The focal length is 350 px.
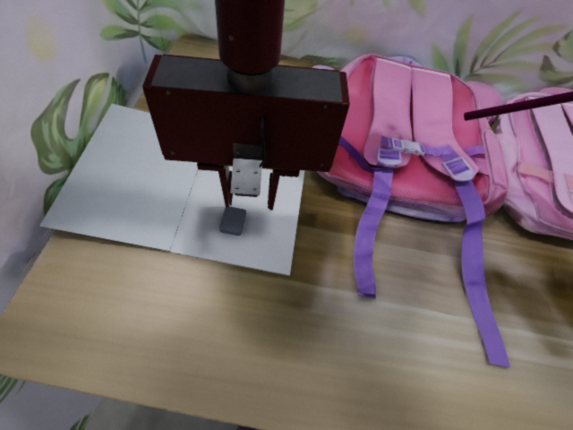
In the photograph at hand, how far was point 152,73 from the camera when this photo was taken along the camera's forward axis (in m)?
0.277

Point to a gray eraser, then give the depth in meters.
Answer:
(233, 226), 0.443 meters

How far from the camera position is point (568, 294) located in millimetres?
471

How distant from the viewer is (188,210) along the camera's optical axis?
1.502 feet

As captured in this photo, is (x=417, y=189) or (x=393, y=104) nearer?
(x=417, y=189)

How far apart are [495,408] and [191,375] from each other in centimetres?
33.0

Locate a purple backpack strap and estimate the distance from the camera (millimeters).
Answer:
[483, 322], 430 millimeters

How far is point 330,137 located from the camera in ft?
1.005

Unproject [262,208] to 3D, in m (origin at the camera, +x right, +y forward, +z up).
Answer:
(-0.032, 0.475, 0.009)

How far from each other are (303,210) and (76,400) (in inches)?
22.29

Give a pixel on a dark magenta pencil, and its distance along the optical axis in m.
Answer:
[474,116], 0.335 m

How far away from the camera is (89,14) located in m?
0.471

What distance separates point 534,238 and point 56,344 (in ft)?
2.050

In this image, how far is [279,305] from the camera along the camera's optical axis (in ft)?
1.351

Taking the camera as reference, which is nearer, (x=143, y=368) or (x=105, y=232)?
(x=143, y=368)

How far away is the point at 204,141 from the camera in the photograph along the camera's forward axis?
31.4 cm

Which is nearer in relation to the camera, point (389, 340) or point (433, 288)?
point (389, 340)

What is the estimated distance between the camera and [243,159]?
327 mm

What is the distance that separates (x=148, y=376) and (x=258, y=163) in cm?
24.2

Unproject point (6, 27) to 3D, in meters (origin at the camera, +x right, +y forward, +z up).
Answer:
(-0.280, 0.352, 0.188)
